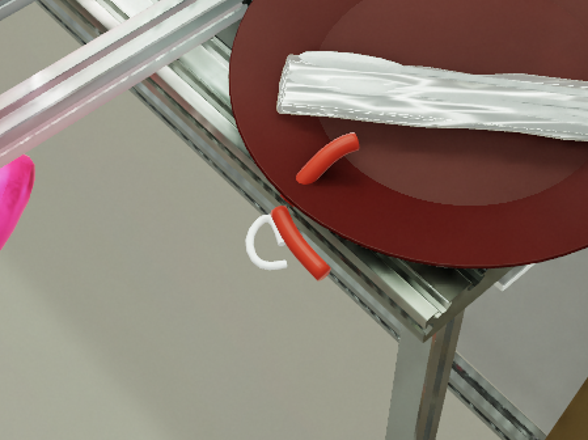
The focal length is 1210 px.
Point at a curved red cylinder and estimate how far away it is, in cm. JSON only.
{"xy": [303, 250], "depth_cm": 75.6}
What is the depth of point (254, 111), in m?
0.809
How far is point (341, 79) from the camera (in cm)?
82.4
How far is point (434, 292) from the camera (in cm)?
76.2
